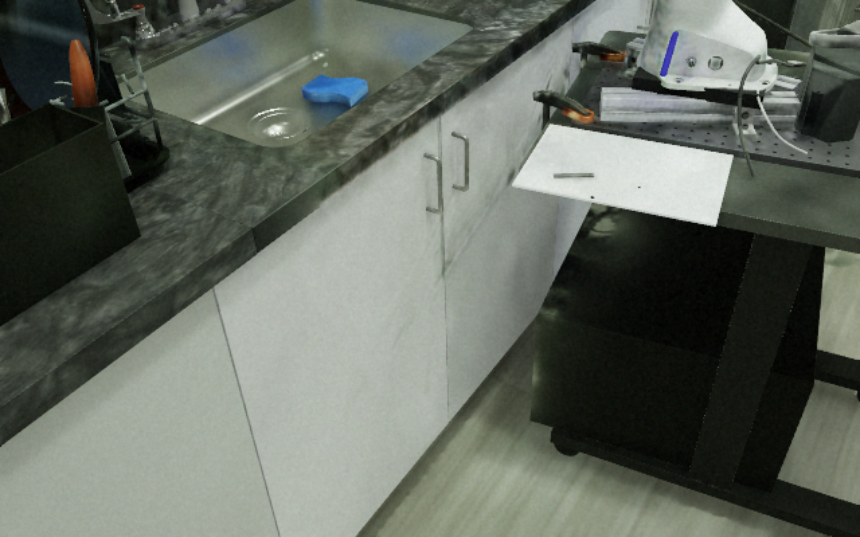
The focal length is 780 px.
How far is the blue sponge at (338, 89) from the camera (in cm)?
148.6
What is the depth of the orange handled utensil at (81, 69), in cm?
87.6
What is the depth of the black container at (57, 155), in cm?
80.3
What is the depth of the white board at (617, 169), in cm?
116.0
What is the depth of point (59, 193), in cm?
79.9
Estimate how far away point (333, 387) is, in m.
1.211
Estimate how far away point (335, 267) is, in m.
1.105
